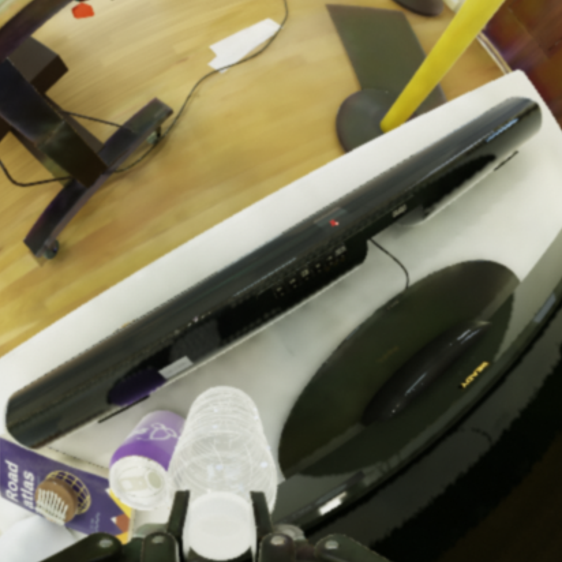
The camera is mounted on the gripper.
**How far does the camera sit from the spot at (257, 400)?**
Relative to the camera, the spot at (257, 400) sits at a depth of 36.6 cm.

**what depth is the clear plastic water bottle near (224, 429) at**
The clear plastic water bottle near (224, 429) has a depth from the camera of 18.1 cm.

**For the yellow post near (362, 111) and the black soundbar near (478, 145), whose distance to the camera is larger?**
Out of the yellow post near (362, 111) and the black soundbar near (478, 145), the one further from the camera is the yellow post.

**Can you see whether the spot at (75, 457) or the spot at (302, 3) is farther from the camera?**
Comparing the spot at (302, 3) and the spot at (75, 457), the more distant object is the spot at (302, 3).

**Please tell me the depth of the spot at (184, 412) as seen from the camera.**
From the look of it, the spot at (184, 412) is 35.4 cm from the camera.

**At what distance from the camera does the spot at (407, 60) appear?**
The distance from the camera to the spot at (407, 60) is 118.1 cm.

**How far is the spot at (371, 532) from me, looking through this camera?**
The photo places the spot at (371, 532) at a depth of 19.8 cm.

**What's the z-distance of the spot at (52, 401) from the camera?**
The camera's distance to the spot at (52, 401) comes out to 25.7 cm.

